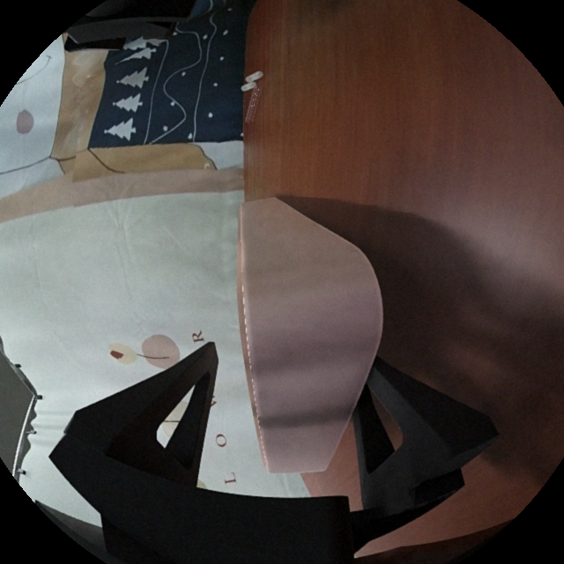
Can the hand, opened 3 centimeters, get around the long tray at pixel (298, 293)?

nope

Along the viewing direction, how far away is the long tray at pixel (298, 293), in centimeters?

6.8 centimeters

